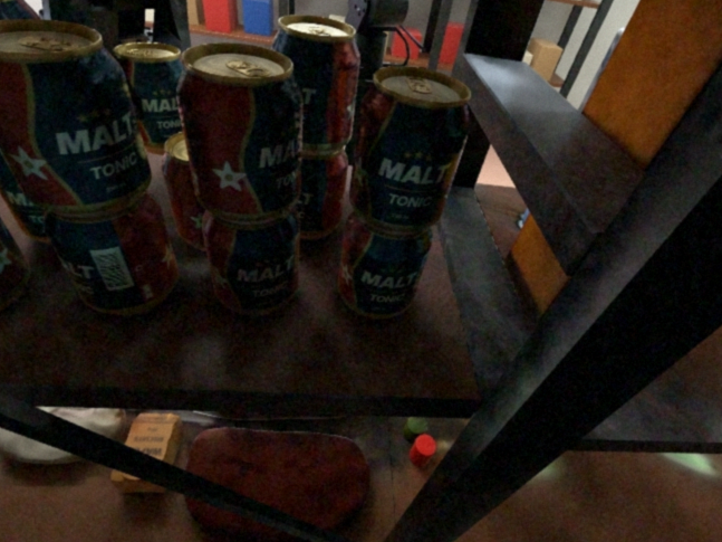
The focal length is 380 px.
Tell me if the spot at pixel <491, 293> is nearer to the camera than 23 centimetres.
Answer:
no
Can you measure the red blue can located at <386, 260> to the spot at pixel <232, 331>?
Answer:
12.8 centimetres
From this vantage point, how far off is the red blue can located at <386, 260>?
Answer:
25.6 centimetres
